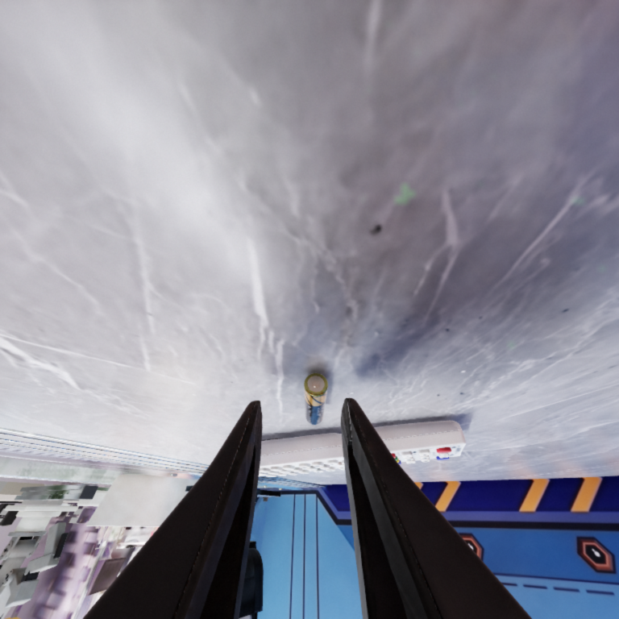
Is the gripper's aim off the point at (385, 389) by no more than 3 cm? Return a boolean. false
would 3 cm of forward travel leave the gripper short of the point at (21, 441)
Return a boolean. true
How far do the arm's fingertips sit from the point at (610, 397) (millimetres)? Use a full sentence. Measured from the fingertips, the point at (610, 397) is 166 mm away.
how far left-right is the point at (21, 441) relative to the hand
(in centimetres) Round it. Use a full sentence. The lateral move that lines the hand up with the point at (21, 441) is 28 cm to the left.
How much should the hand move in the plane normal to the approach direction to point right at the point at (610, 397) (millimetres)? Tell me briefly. Move 164 mm to the right and 16 mm down.
